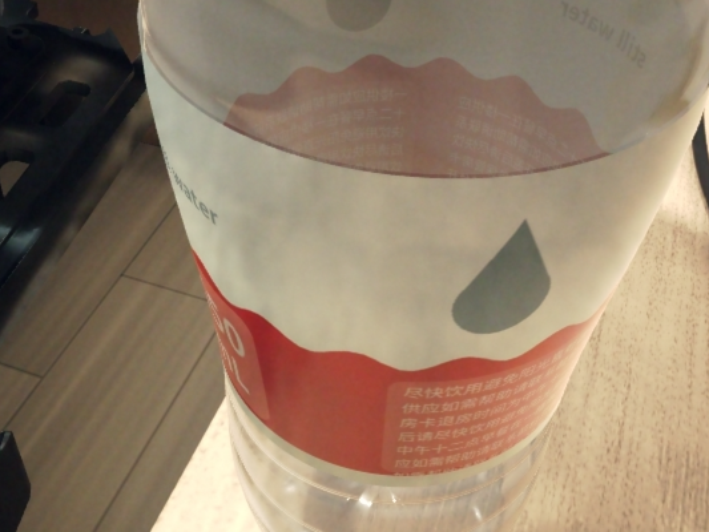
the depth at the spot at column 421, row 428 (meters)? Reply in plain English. From the viewpoint of this photo, the spot at column 421, row 428 is 0.104 m away.
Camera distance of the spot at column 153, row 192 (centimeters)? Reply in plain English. The distance from the camera to the spot at column 153, row 192 is 137.3 cm.
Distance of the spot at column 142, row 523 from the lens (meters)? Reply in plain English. The distance from the camera to the spot at column 142, row 523 is 0.956 m.
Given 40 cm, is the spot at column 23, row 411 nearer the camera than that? no
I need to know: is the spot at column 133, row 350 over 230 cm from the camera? no
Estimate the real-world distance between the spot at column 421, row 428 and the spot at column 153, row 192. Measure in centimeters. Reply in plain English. The actual distance between the spot at column 421, row 428 and the spot at column 153, row 192 is close to 132.9 cm.
